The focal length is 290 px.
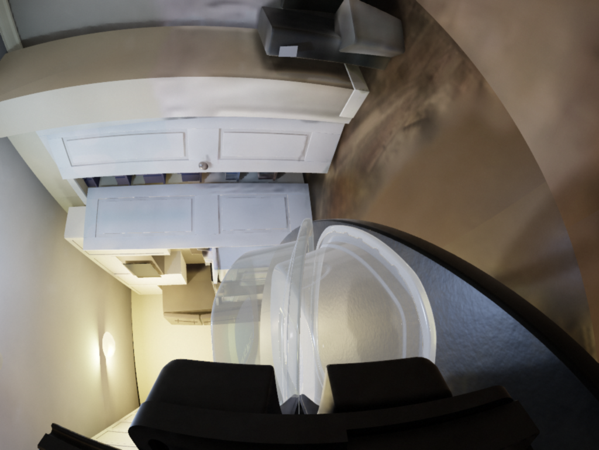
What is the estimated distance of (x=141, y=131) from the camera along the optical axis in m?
1.564

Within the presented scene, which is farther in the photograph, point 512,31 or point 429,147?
point 429,147

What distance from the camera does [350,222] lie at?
0.730 ft

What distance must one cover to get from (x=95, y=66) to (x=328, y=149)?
1.597 meters

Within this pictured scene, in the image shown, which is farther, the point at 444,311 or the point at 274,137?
the point at 274,137

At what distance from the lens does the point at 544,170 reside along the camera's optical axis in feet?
2.023

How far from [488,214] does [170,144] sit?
1.759 meters

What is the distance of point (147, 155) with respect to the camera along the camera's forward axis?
169.5 centimetres

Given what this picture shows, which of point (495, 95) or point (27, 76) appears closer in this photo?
point (495, 95)

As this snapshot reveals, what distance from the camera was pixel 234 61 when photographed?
4.450ft

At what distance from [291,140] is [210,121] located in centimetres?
54.9

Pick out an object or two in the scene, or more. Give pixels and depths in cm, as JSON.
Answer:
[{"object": "small bin", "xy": [367, 36], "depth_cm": 108.6}, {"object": "dark grey box", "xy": [308, 29], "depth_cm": 114.8}]

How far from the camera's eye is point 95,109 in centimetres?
123.3

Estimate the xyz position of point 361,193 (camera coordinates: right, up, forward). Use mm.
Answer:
(377, 193, 1721)

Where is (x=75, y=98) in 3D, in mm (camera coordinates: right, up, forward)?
(-1185, 667, 1111)

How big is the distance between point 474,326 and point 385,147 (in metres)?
1.466

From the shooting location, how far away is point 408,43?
1.147 m

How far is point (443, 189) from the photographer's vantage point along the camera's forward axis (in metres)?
1.059
